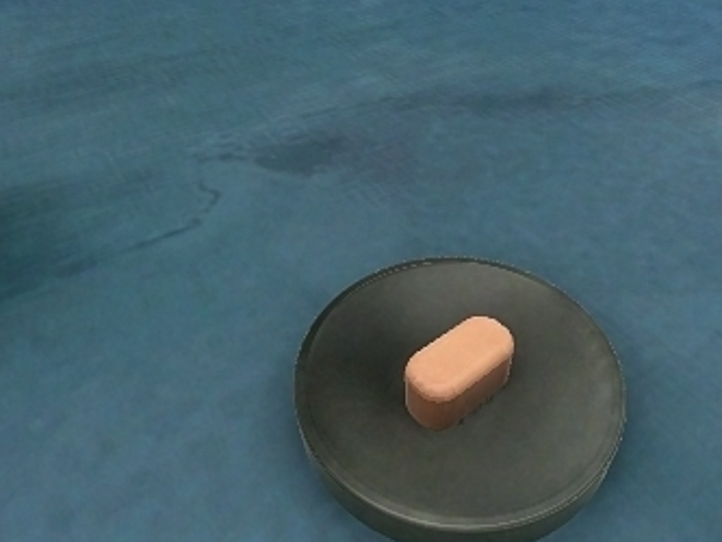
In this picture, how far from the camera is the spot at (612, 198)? It's about 5.7 in away.
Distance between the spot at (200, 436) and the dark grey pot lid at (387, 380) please About 1.3 in apart.
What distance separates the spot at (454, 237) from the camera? I'd estimate 5.4 in.
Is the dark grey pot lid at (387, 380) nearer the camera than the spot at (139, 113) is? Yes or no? yes
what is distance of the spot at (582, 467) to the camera About 3.3 in from the camera.
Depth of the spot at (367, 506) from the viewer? 3.3 in.
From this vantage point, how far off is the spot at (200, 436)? 4.1 in, roughly.
